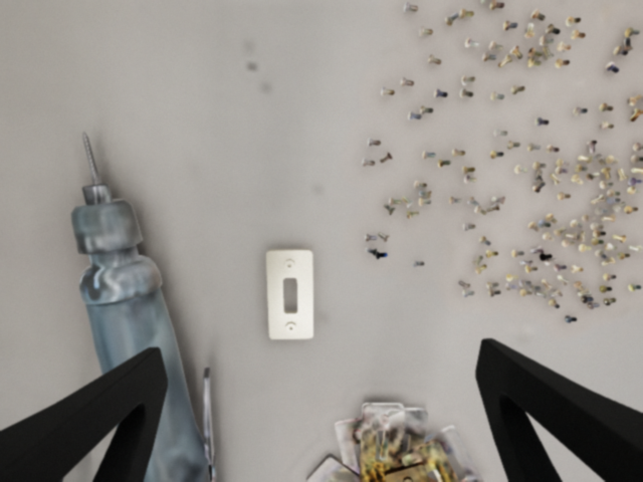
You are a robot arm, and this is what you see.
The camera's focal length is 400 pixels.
Distance of the spot at column 610, row 302 from camera < 10cm? Reply YES or NO.
Answer:
NO
How far is the spot at column 394, row 468 to the off-white clasp plate near column 281, row 326?
Answer:
roughly 10.2cm
What distance is the off-white clasp plate near column 281, row 326 from the camera at?
Answer:
roughly 20.4cm
The spot at column 632, row 454 or the spot at column 91, row 311, which one's closer?
Answer:
the spot at column 632, row 454
Is the spot at column 394, row 468 at less than 10cm from the camera? Reply YES or NO.
Answer:
NO
Say how far the spot at column 632, row 454 is from the spot at column 91, row 311.
Answer:
roughly 18.2cm
